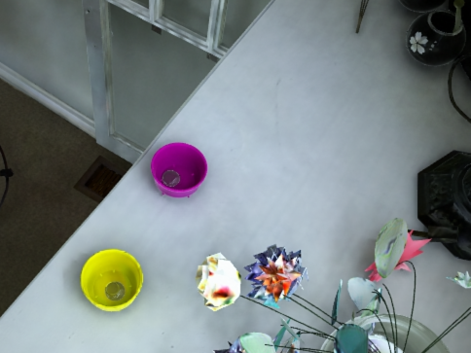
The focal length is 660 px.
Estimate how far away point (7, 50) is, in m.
1.968
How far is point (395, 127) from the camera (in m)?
0.769
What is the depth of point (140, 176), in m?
0.725
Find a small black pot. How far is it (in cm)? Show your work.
Location: (422, 39)
Edges: (429, 11), (451, 61)
Size in the image = √((451 - 429)² + (61 - 11)²) = 55 px
Actual size ≈ 6.5 cm
Depth = focal length · actual size / size in the image = 660 · 6.5 / 55 = 78.0 cm
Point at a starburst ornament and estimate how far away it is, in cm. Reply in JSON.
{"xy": [360, 16], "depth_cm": 83.3}
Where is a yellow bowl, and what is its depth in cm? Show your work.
Location: (104, 274)
Edges: (90, 257), (133, 300)
Size in the image = √((133 - 90)² + (300 - 257)²) = 61 px
Actual size ≈ 6.0 cm
Depth = focal length · actual size / size in the image = 660 · 6.0 / 61 = 64.9 cm
